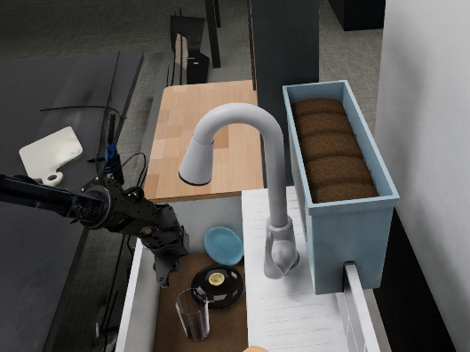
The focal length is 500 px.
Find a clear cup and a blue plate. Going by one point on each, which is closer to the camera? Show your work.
Clear cup: at (198, 329), depth ≈ 72.2 cm
Blue plate: at (224, 247), depth ≈ 86.5 cm
Comparison: 72.2 < 86.5
Closer: clear cup
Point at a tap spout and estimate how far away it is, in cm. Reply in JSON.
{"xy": [204, 130], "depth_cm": 54.1}
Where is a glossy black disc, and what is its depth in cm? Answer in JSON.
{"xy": [218, 287], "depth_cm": 80.3}
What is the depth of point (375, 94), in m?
2.27
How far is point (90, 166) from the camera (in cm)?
92.8
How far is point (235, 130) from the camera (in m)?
0.96
